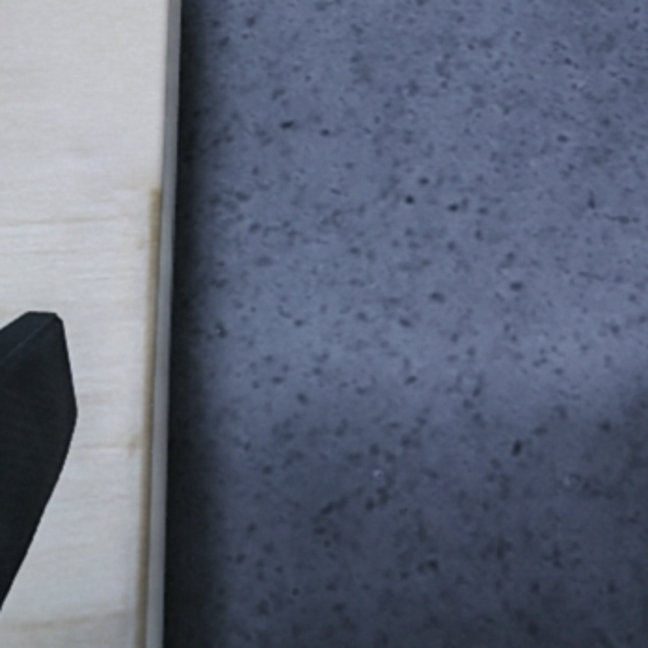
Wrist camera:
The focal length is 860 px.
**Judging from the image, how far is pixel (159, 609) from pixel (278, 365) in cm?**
Estimated: 5.5 centimeters.

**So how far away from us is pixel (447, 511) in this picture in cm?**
Somewhere near 18.0 centimeters.

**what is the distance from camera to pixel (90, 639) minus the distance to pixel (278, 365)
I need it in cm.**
Estimated -3.8 centimeters.

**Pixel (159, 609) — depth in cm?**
Around 16.7 centimeters.

